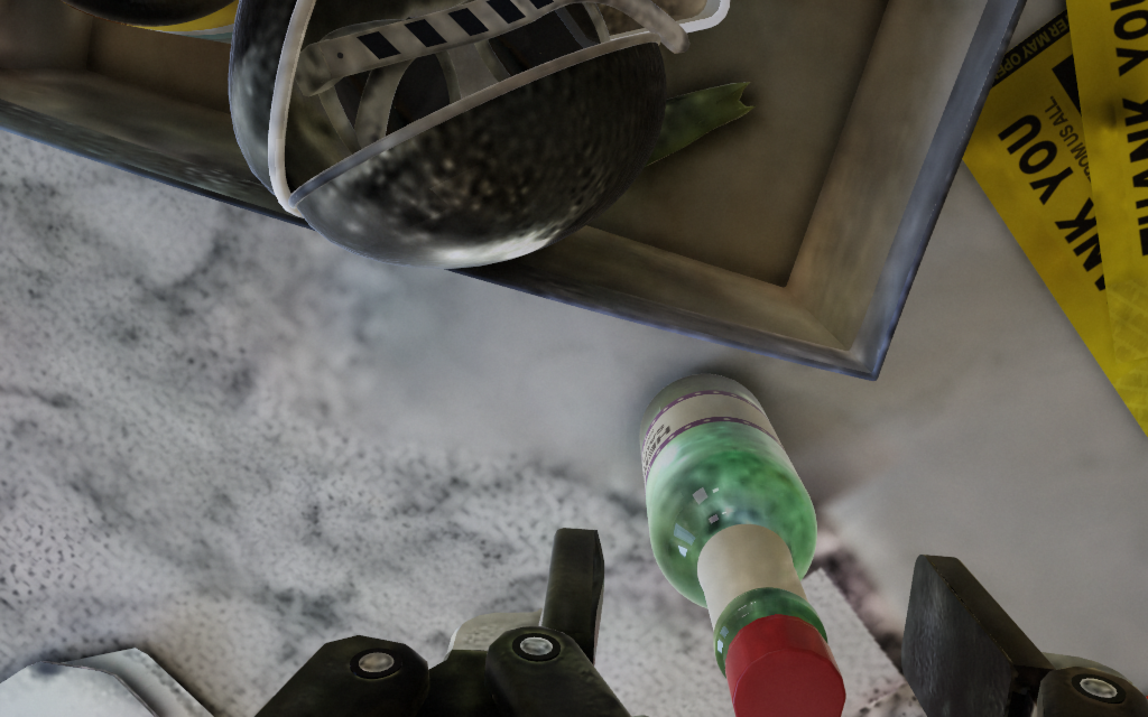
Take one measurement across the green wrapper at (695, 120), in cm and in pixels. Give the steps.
Real size ≈ 1.5 cm
Edges: (683, 95), (703, 135)
Size in pixels = √((703 - 683)² + (135 - 95)²) = 45 px
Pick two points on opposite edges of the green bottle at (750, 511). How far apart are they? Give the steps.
Real size ≈ 4.7 cm
Edges: (651, 546), (807, 492)
Size in pixels = √((807 - 651)² + (546 - 492)²) = 165 px
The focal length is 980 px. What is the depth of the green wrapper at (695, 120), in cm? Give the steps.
Distance = focal length · real size / size in pixels = 980 · 1.5 / 45 = 32.7 cm
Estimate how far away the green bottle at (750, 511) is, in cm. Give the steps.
Distance = focal length · real size / size in pixels = 980 · 4.7 / 165 = 27.9 cm
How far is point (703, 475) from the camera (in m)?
0.273
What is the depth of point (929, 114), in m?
0.261
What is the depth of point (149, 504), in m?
0.388
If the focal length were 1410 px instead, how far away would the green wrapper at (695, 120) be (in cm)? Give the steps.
Distance = focal length · real size / size in pixels = 1410 · 1.5 / 45 = 47.0 cm
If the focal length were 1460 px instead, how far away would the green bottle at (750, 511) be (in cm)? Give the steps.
Distance = focal length · real size / size in pixels = 1460 · 4.7 / 165 = 41.6 cm
